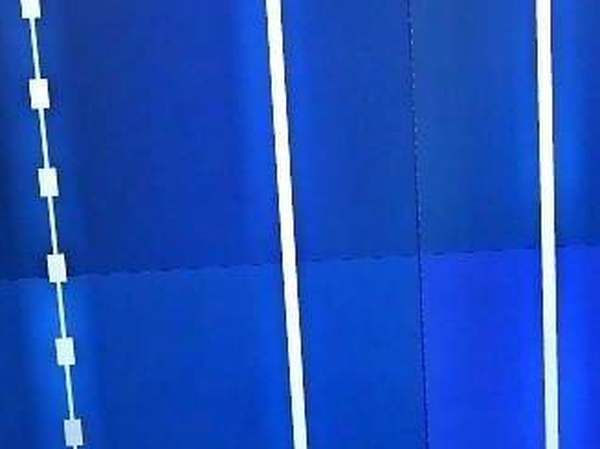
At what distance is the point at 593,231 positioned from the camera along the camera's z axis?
101 millimetres

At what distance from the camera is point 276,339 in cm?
10.4

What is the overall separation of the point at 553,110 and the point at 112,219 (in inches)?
1.37

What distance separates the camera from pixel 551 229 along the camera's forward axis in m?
0.101

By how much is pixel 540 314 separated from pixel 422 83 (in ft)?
0.068

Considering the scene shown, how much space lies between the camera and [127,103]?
100mm

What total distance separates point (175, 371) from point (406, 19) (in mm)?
33

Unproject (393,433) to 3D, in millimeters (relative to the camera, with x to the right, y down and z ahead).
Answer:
(8, 17, 106)

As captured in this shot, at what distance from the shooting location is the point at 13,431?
107mm

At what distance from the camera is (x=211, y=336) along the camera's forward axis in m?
0.104

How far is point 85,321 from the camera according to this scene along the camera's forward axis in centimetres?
10.4

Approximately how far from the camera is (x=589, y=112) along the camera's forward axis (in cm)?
9.9

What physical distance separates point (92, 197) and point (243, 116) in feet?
0.043

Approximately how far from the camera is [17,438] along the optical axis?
107 mm

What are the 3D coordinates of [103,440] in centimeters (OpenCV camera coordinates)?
(-1.6, 1.7, 10.7)

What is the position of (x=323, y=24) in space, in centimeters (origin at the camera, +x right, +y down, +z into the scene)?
(0.2, -1.5, 9.8)
